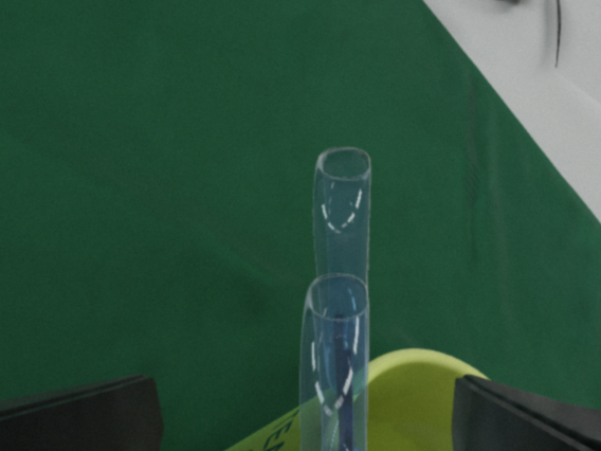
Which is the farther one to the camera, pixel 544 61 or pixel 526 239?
pixel 544 61

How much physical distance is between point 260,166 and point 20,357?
5.52 inches

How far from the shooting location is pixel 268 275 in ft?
1.007

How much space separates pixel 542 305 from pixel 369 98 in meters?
0.146

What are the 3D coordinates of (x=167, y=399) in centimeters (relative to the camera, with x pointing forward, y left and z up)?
(26.5, 4.2, -5.5)

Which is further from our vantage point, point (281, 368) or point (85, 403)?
point (281, 368)

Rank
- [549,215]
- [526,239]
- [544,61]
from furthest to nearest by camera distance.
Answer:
1. [544,61]
2. [549,215]
3. [526,239]

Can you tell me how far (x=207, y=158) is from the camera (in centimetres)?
33.6

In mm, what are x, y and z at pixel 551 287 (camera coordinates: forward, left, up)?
(454, -142, -35)

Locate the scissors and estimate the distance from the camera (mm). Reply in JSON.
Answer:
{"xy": [343, 425], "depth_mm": 106}

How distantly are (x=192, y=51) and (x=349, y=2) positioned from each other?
14.2 centimetres

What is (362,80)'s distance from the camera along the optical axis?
1.426 feet

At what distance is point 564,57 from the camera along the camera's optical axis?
0.714m

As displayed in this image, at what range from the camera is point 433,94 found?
1.560ft

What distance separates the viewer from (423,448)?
0.791 ft

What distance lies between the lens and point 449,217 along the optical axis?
42.1 cm

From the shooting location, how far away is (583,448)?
0.057 m

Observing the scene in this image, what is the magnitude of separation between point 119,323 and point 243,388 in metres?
0.050
